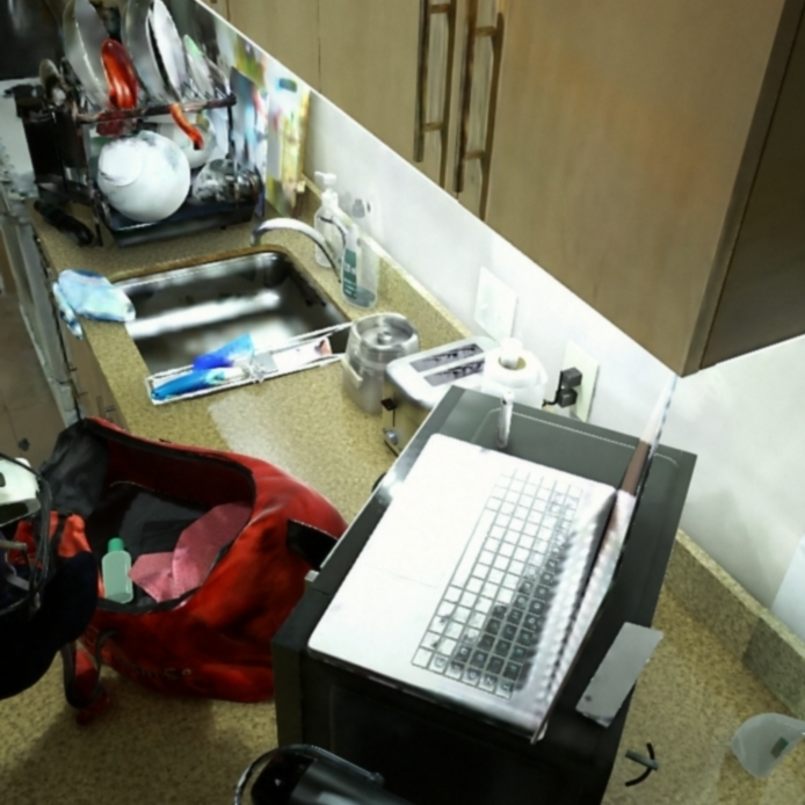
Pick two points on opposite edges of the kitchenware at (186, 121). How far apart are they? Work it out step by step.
Physical size ≈ 56.3 cm
Endpoints: (51, 115), (306, 128)
Apparent size = sqrt((306 - 51)^2 + (128 - 115)^2) = 255 px
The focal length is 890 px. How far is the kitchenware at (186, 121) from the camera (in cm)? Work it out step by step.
Distance = focal length * physical size / apparent size = 890 * 56.3 / 255 = 196.5 cm
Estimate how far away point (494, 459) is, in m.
1.117
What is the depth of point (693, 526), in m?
1.326
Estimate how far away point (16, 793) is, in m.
1.060
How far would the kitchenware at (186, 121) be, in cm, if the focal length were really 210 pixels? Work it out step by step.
Distance = focal length * physical size / apparent size = 210 * 56.3 / 255 = 46.4 cm
